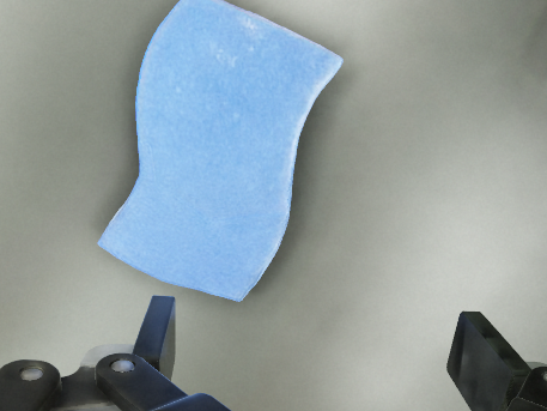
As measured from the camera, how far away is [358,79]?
22.3cm

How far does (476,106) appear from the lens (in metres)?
0.23

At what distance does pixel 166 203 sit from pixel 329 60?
0.09 metres

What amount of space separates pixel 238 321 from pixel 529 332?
154 mm

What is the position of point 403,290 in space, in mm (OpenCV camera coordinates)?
(62, 39, 251)

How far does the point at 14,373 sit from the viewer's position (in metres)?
0.10

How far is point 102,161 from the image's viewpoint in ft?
0.74

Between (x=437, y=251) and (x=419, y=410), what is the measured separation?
9.2 centimetres

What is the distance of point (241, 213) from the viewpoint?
22.1cm

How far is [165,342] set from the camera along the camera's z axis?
5.03 inches

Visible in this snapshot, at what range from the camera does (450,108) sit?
0.23 meters

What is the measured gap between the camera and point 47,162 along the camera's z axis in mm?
223

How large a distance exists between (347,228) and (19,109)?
6.03 inches

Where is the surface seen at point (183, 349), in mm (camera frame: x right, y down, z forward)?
(-43, 69, 253)

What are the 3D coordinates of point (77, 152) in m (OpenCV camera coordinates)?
(-0.084, -0.024, 0.223)

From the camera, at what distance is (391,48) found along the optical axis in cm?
22.0
